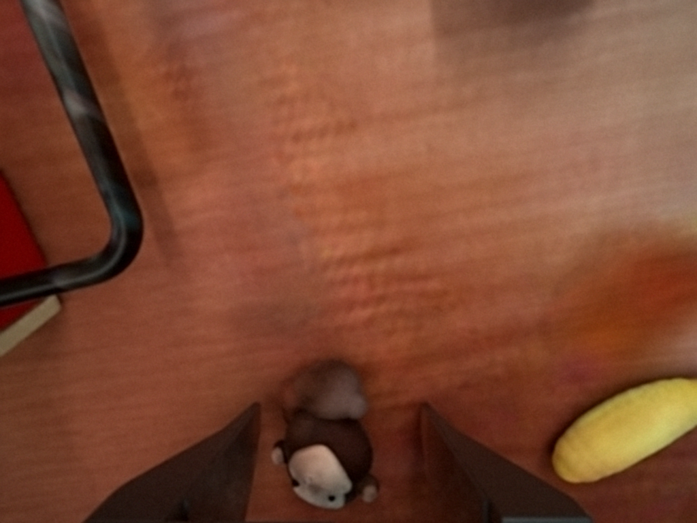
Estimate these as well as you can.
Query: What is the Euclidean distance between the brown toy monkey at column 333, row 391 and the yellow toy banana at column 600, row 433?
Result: approximately 10.1 centimeters
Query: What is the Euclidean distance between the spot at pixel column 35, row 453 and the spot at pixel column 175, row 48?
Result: approximately 18.1 centimeters
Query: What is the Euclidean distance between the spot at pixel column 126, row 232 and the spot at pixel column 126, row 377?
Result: approximately 9.5 centimeters
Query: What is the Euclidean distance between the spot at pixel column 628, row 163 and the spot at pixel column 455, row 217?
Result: approximately 5.7 centimeters
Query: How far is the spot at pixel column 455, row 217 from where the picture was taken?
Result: approximately 14.7 centimeters
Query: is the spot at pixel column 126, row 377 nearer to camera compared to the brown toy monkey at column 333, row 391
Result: nope
